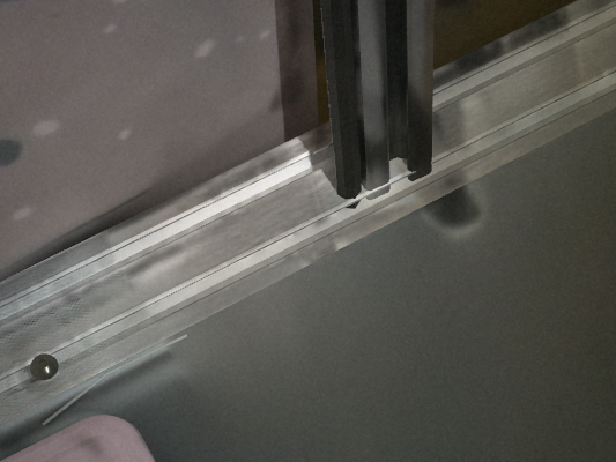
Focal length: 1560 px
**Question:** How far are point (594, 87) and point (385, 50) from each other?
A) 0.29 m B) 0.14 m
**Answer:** B) 0.14 m

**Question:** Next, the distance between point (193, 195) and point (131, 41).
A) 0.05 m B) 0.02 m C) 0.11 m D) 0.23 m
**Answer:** C) 0.11 m

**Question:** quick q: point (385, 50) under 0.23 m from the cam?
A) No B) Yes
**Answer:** A) No

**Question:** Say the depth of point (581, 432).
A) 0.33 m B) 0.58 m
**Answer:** B) 0.58 m

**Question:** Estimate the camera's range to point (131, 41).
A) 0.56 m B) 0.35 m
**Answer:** A) 0.56 m

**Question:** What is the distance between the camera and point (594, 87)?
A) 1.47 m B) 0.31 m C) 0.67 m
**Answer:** C) 0.67 m

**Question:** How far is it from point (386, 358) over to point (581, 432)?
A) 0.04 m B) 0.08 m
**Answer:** B) 0.08 m

